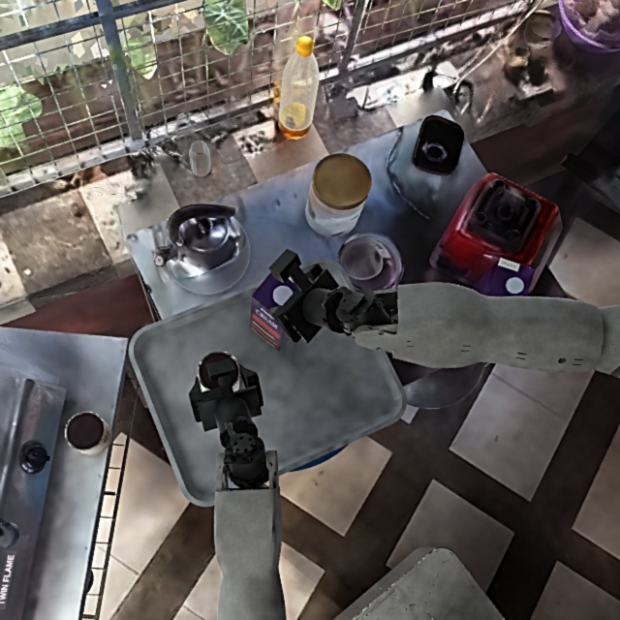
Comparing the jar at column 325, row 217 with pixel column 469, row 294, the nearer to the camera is pixel column 469, row 294.
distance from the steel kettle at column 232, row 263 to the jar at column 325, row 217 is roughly 0.23 m
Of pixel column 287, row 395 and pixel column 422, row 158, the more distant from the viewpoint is pixel column 422, row 158.
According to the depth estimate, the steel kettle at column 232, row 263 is 1.44 m from the camera.
